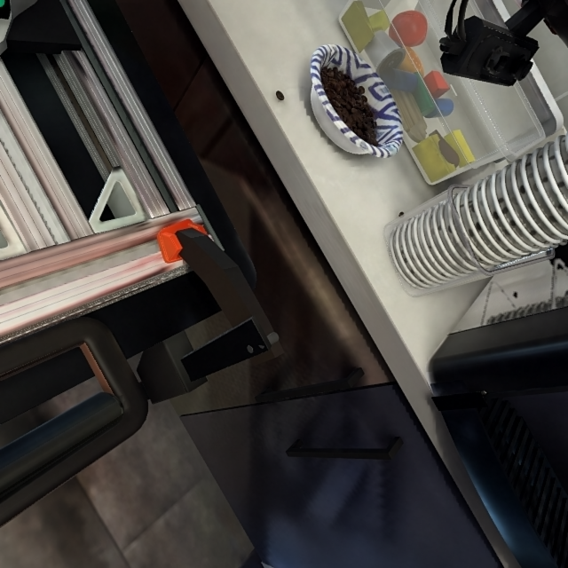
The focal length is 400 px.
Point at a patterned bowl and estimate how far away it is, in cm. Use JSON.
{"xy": [329, 63], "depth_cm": 47.7}
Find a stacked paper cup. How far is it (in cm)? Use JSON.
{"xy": [547, 214], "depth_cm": 34.3}
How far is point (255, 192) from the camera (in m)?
0.514
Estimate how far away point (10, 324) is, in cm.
20.0
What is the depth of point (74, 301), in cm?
22.1
